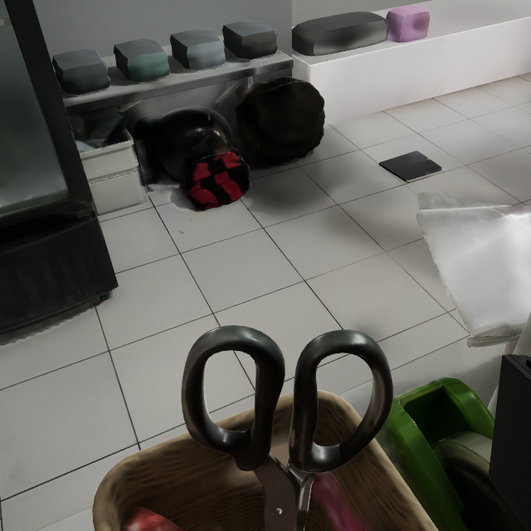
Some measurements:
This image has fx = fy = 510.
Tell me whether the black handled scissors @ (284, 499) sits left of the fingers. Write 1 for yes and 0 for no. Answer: 0
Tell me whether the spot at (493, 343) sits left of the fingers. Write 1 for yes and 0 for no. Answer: 0
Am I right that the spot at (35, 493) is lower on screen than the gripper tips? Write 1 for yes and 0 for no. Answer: 1.
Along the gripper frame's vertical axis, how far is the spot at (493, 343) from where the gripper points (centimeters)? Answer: For the arm to point straight at the spot at (493, 343), its up/down shift in the gripper's own frame is 6.4 cm down.
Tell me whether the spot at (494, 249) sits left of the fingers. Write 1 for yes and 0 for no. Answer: 0
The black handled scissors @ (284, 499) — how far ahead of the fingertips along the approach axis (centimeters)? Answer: Around 9.7 cm forward.
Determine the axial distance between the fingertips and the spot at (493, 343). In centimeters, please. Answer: 17.6 cm or so.
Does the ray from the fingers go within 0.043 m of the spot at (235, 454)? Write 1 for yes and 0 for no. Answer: 0
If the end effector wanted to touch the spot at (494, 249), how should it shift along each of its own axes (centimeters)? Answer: In the end effector's own frame, reaching the spot at (494, 249) takes a move of 16.0 cm right, 1.6 cm down and 22.4 cm forward.
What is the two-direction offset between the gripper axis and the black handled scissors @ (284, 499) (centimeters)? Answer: Move the gripper 1.4 cm right and 11.1 cm down.
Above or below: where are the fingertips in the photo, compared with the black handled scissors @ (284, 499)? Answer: In the photo, the fingertips are above the black handled scissors @ (284, 499).
